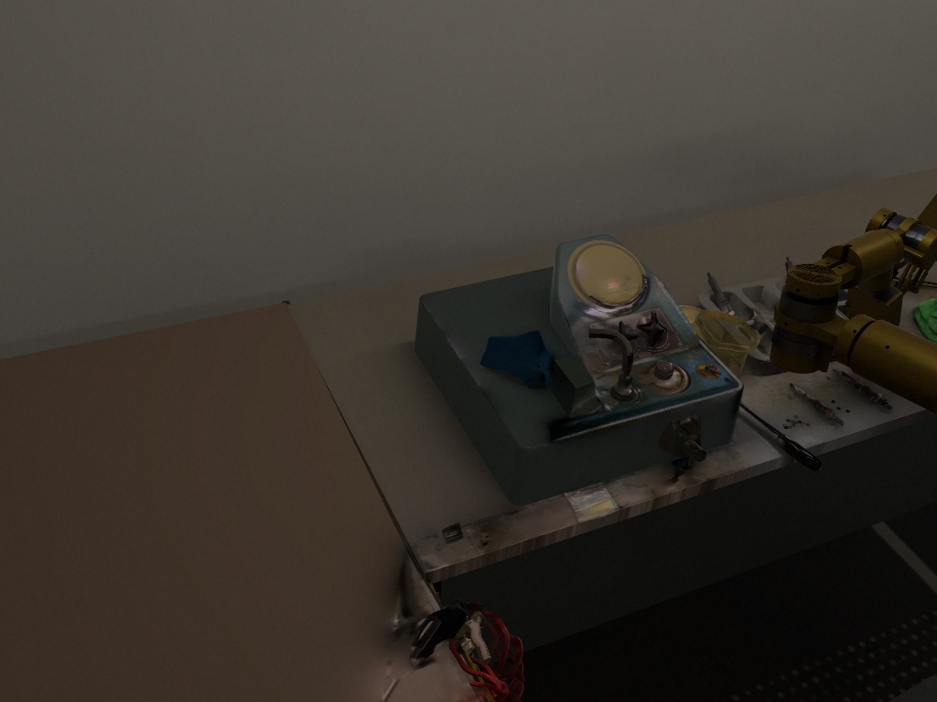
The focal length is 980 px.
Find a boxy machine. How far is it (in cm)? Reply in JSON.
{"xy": [657, 426], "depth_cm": 161.2}
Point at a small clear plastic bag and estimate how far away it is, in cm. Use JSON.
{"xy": [584, 505], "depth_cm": 158.7}
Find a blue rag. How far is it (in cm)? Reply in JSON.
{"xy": [533, 356], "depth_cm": 167.1}
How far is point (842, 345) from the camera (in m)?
1.340
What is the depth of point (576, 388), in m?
1.532
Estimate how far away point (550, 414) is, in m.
1.574
